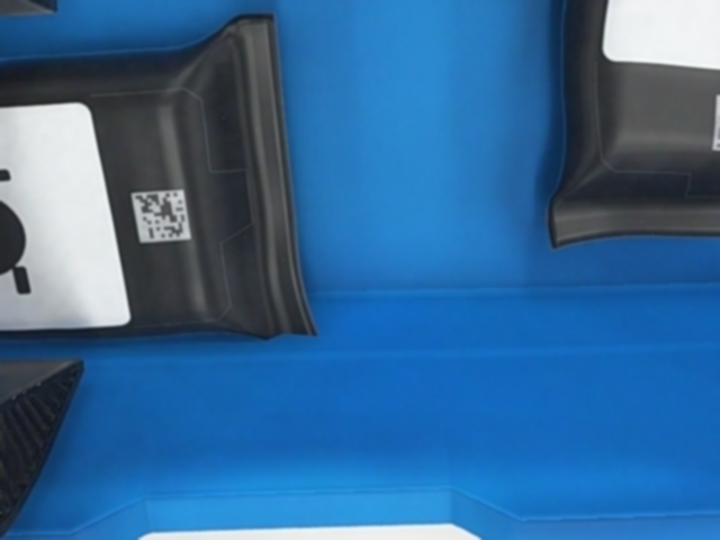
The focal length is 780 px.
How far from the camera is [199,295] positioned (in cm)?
19.0

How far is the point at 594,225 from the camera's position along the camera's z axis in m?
0.195

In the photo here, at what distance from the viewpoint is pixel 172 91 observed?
0.172 meters

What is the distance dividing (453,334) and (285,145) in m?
0.066

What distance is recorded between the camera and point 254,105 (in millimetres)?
185

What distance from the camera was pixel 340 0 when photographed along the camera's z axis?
0.624 ft

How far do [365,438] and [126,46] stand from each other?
11.2 cm

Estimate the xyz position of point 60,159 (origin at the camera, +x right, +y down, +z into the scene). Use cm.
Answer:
(-6.7, -2.5, 17.6)

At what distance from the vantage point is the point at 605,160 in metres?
0.181

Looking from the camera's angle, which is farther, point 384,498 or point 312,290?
point 312,290

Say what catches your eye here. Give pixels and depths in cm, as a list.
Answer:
- black packet (179, 172): 17.8 cm

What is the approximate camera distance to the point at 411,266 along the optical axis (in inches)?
8.59

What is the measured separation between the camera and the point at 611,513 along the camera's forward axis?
15.9 cm

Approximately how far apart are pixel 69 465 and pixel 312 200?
3.49 inches

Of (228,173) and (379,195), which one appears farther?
(379,195)

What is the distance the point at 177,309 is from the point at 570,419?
9.7 centimetres

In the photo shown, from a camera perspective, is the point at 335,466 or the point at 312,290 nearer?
the point at 335,466

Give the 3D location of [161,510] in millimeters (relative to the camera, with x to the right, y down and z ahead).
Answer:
(-43, 52, 169)
